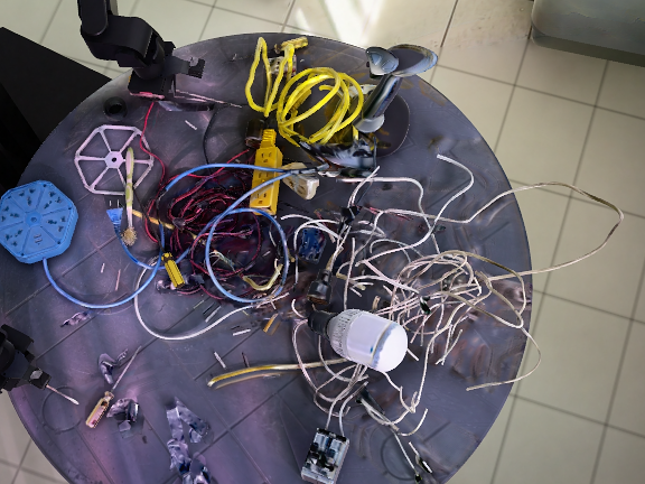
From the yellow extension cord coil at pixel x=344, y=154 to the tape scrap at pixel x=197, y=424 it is 0.5 meters.
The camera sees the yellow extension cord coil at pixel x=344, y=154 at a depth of 1.8 meters.
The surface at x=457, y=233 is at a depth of 1.8 meters.
